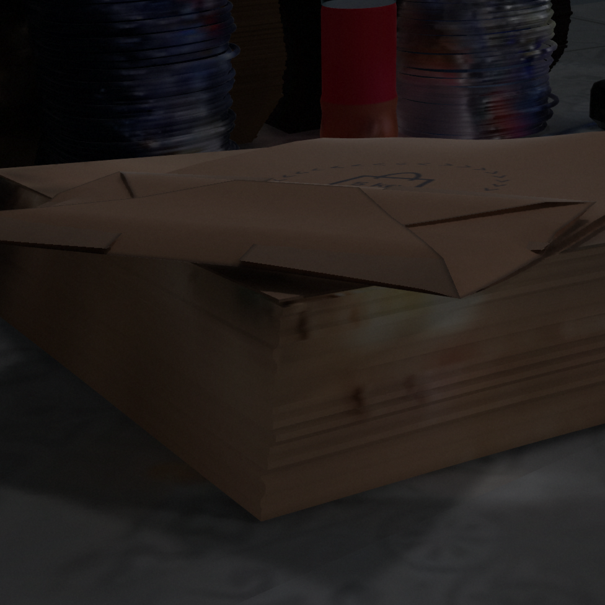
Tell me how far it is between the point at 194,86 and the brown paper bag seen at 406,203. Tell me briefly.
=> My estimate is 40.5 centimeters.
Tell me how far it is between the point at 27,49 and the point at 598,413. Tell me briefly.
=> My estimate is 59.0 centimeters.
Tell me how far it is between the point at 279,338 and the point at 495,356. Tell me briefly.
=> My estimate is 11.2 centimeters.
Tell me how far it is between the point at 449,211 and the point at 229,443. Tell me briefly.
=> My estimate is 14.0 centimeters.
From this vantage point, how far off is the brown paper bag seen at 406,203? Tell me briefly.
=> That's 59.0 centimeters.
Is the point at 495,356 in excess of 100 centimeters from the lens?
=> no
